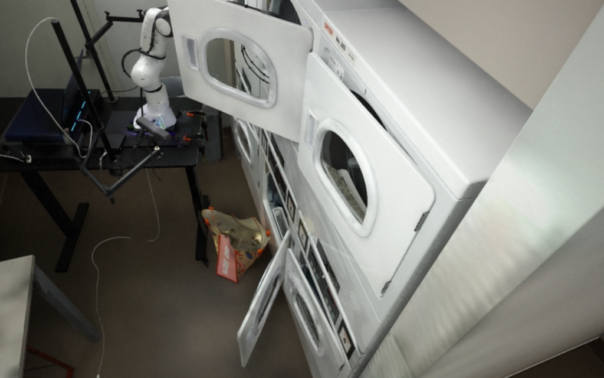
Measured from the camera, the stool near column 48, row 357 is 191 centimetres away.
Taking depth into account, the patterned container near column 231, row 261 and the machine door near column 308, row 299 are 90 centimetres apart.
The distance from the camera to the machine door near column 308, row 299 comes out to 171 centimetres.
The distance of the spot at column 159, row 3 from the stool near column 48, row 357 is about 233 centimetres.
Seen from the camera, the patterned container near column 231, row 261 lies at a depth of 245 centimetres.
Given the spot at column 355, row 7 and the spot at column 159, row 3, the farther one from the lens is the spot at column 159, row 3.
